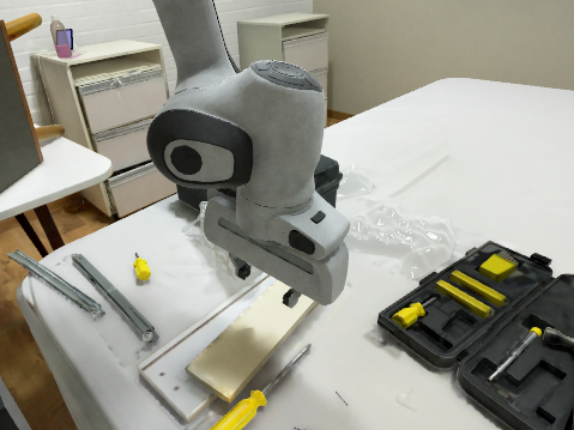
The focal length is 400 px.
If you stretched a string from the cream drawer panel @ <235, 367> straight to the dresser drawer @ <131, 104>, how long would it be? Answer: approximately 67.6 inches
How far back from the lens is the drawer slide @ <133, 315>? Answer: approximately 24.2 inches
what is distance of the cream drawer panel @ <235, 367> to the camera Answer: approximately 20.4 inches
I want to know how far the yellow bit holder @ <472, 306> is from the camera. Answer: approximately 24.1 inches
